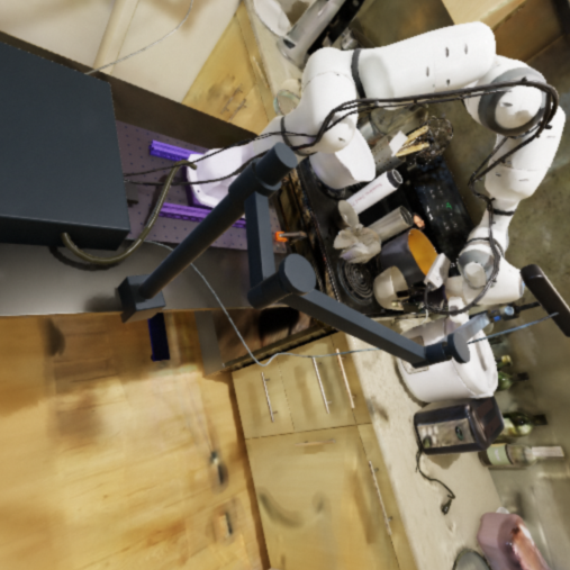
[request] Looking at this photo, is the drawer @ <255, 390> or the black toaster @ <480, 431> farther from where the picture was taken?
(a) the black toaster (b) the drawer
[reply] b
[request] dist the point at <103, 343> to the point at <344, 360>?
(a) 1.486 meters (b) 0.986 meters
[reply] b
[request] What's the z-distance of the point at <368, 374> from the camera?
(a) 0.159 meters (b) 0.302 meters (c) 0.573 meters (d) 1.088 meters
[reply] d
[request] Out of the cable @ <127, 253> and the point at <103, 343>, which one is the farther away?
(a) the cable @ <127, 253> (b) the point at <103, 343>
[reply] b
